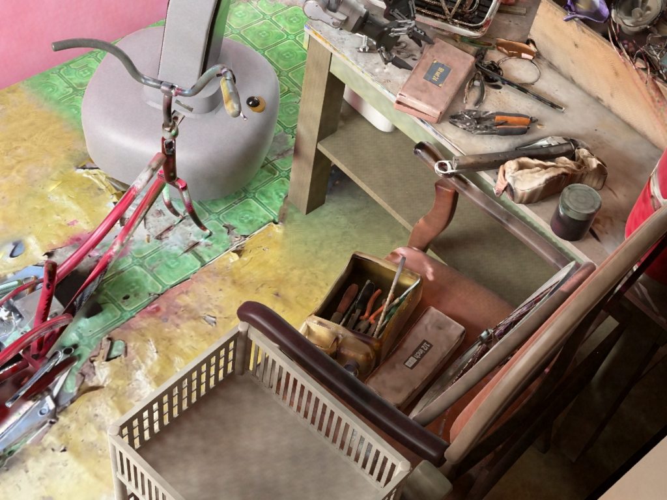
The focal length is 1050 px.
Roughly how far is the spot at (634, 369) from the pink tool case at (423, 86) in the actual scene?
[1] 118 centimeters [2] 83 centimeters [3] 168 centimeters
Answer:
[2]
What is the Euclidean distance between the brown long tool case at (437, 340) and the dirty beige rag at (588, 170)?
[1] 99 centimeters [2] 52 centimeters [3] 188 centimeters [4] 355 centimeters
Answer:
[2]
In this picture, how far from the camera is the pink tool case at (423, 86)?
[1] 397 centimeters [2] 165 centimeters [3] 106 centimeters [4] 256 centimeters
Answer:
[4]
Give me the direct distance from the spot at (215, 157) to the spot at (423, 246).
[1] 49 centimeters [2] 70 centimeters
Answer:
[2]
what is distance of the dirty beige rag at (588, 170) to the camera
[1] 149 centimeters [2] 243 centimeters
Answer:
[2]
Is the brown long tool case at (437, 340) more distant from the camera than 410 centimeters?
[1] Yes [2] No
Answer:
[2]
The spot at (111, 94) is how far from the camera?
[1] 310 centimeters [2] 161 centimeters
Answer:
[1]
